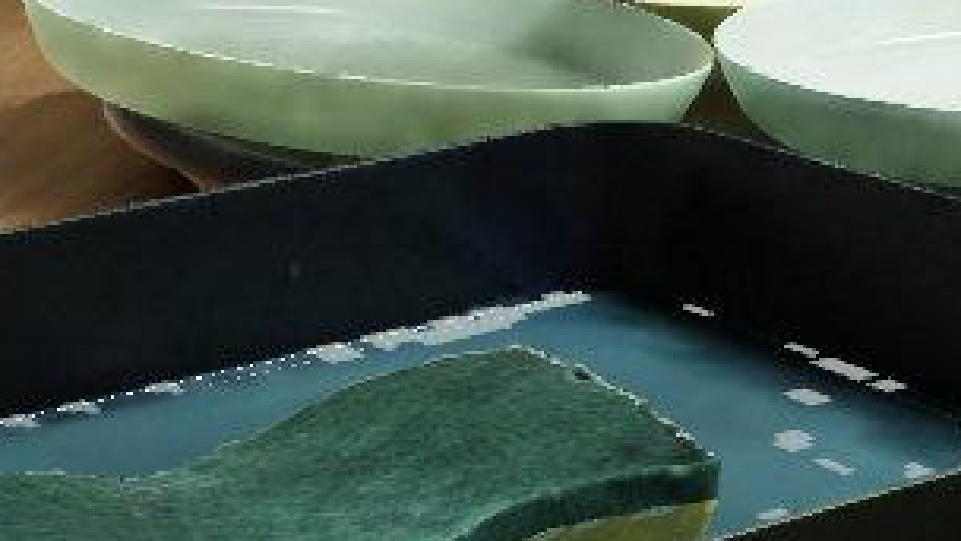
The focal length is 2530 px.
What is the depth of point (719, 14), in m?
0.725
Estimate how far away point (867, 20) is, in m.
0.718
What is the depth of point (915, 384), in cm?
44.2
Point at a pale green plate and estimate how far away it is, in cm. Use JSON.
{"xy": [232, 14], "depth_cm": 75.0}
